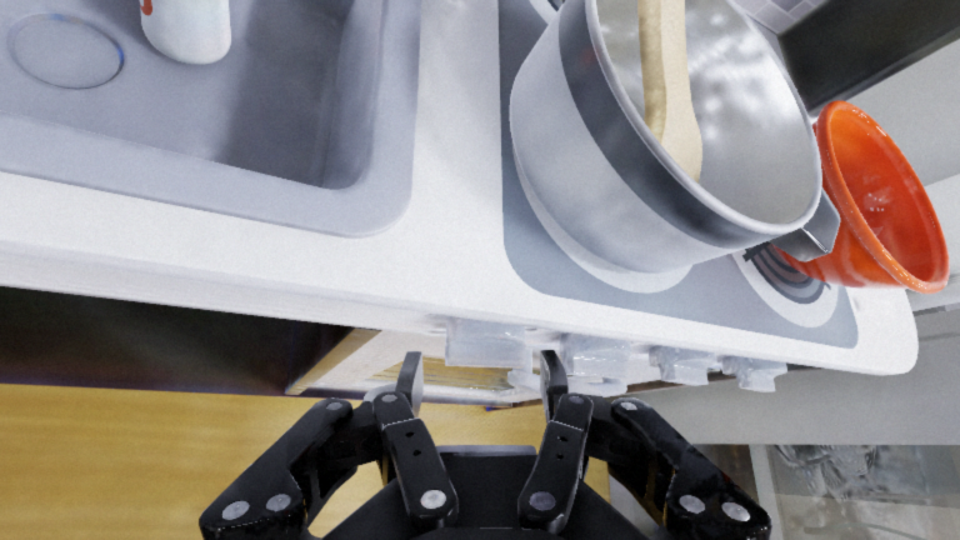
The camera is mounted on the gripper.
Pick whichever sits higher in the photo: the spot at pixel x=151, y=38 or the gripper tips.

The spot at pixel x=151, y=38 is higher in the photo.

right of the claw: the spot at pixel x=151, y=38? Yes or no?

no

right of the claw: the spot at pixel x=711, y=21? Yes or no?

yes

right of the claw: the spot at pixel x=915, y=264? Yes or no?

yes

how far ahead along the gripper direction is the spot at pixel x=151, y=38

The spot at pixel x=151, y=38 is 2.6 cm ahead.

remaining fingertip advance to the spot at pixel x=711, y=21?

Estimated 3.9 cm.

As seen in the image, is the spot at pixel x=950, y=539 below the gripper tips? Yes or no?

Yes.

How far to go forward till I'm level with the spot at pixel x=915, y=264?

5.4 cm from the fingertips.

